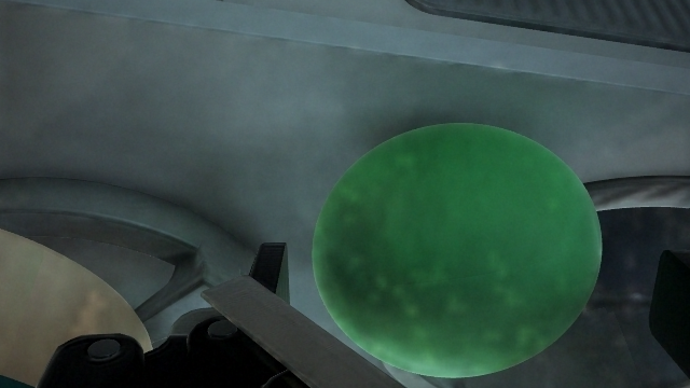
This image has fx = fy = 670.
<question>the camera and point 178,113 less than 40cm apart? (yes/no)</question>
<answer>yes</answer>
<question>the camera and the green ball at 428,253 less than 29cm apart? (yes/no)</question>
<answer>yes</answer>
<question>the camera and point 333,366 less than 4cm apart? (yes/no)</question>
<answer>no</answer>
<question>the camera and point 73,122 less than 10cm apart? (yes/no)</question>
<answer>no</answer>
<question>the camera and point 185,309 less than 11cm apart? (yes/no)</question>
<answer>no</answer>
